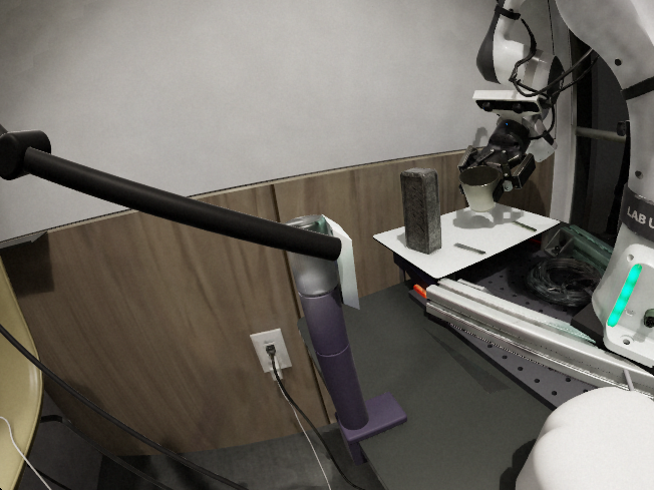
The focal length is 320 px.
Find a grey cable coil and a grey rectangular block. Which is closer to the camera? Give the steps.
Grey cable coil: at (553, 297), depth ≈ 38.1 cm
Grey rectangular block: at (414, 194), depth ≈ 46.7 cm
Compare the depths: 38.1 < 46.7
Answer: grey cable coil
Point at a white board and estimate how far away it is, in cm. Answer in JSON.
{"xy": [461, 230], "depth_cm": 55.1}
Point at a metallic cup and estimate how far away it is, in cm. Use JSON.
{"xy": [479, 176], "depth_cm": 54.9}
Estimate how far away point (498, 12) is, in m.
0.499
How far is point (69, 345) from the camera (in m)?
0.547
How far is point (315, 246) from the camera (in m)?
0.180
